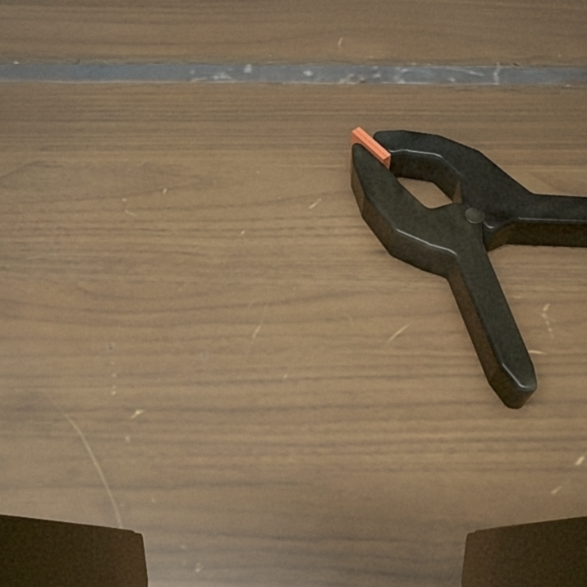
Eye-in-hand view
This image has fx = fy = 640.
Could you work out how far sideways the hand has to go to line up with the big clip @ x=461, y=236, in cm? 7.5 cm right
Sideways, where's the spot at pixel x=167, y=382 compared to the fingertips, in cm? 6.5 cm left
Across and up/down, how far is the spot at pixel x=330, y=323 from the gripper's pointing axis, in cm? 1.1 cm right, then 4.1 cm down
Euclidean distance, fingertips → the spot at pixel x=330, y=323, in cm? 20.7 cm
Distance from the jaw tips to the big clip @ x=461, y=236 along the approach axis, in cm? 21.5 cm
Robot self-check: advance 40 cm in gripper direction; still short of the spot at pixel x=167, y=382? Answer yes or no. No
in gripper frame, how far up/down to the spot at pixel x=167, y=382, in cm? 6.0 cm down
